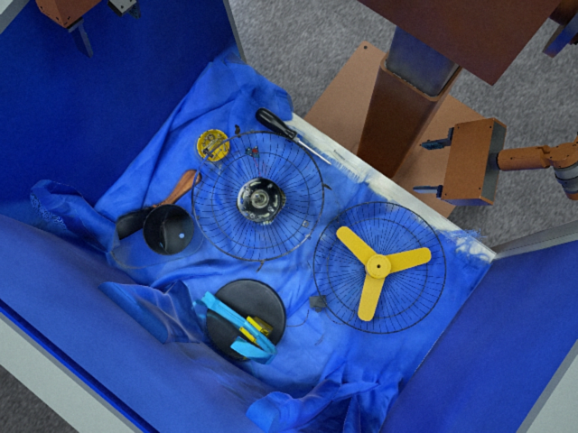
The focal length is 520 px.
<question>How far does the spot at [208, 238] lie from the point of view of this shot?</question>
<answer>About 1066 mm from the camera.</answer>
<question>Please report the distance between the lens and the spot at [507, 138].</question>
<answer>Close to 1925 mm.</answer>
<question>what is distance of the black hollow cylinder located at [167, 234] to the camera</question>
<answer>Looks like 1176 mm.</answer>
<question>Looking at this photo, what's the depth of the spot at [355, 79]?</question>
<answer>Depth: 1713 mm.</answer>
<question>What's the camera's distance to the black handled screwdriver located at [272, 119]?</question>
<answer>1176 mm from the camera.</answer>
<question>The spot at [561, 340] is how far from the camera?</question>
<answer>About 594 mm from the camera.</answer>
<question>Estimate, in the real 3D scene, the distance from the black hollow cylinder located at [167, 234] to the black handled screwdriver located at [272, 119].</question>
<answer>353 mm</answer>
<question>I need to know which is nearer the camera, the spot at [516, 151] or the spot at [271, 3].</question>
<answer>I'd say the spot at [516, 151].</answer>
